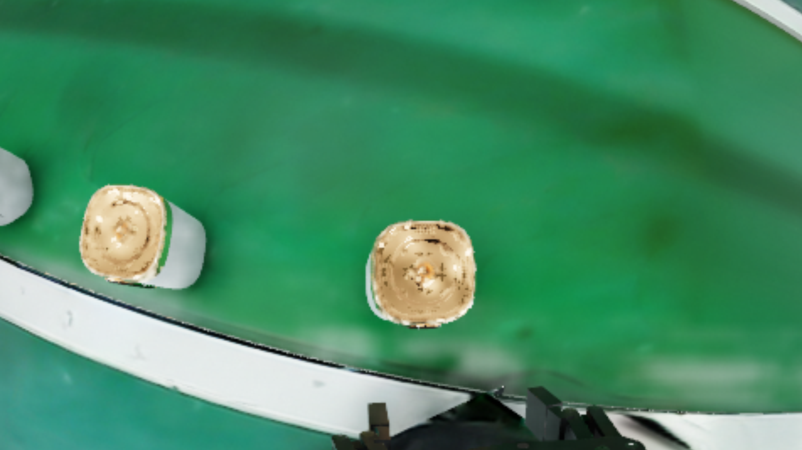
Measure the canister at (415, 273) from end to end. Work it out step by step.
Real span: about 5.6 cm
Edges: (365, 273), (476, 273)
Span in pixels = 476 - 365 = 111 px
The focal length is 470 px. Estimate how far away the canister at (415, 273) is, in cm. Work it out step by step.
Depth = focal length * real span / span in pixels = 470 * 5.6 / 111 = 23.7 cm
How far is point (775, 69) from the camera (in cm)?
34.5
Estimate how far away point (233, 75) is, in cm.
32.0
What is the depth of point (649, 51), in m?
0.34
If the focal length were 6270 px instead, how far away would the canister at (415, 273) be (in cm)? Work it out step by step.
Depth = focal length * real span / span in pixels = 6270 * 5.6 / 111 = 316.3 cm
